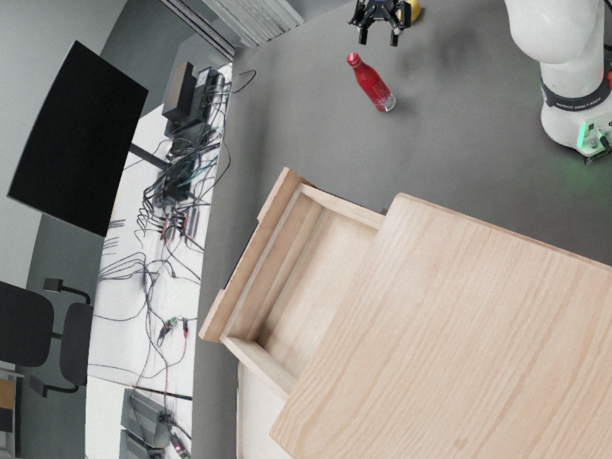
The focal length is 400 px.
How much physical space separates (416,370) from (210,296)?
790mm

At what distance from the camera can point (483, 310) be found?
1.139 feet

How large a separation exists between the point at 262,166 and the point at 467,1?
2.412 ft

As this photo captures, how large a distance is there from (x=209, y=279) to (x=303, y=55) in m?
0.742

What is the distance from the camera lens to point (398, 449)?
349mm

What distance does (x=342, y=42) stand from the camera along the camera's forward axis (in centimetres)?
110.1

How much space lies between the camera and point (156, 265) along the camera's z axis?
51.05 inches

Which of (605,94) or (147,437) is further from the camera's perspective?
(147,437)

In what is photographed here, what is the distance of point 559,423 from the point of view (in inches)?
10.59

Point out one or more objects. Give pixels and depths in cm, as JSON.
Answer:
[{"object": "wooden drawer cabinet", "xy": [499, 368], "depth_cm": 32.0}, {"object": "dark box", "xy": [183, 73], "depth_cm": 140.9}, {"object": "red bottle", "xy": [368, 78], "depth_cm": 82.1}]

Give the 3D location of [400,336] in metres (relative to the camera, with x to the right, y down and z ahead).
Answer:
(0.094, 0.110, 0.390)

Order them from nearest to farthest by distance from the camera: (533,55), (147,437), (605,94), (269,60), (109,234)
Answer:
(533,55), (605,94), (147,437), (269,60), (109,234)

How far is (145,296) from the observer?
1.228 metres

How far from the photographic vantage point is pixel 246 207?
3.593ft

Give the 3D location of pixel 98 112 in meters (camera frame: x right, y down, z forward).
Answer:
(-0.656, -0.342, 1.100)

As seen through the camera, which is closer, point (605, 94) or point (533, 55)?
point (533, 55)

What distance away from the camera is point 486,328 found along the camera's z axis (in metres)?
0.340

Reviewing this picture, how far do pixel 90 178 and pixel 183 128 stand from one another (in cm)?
45.0
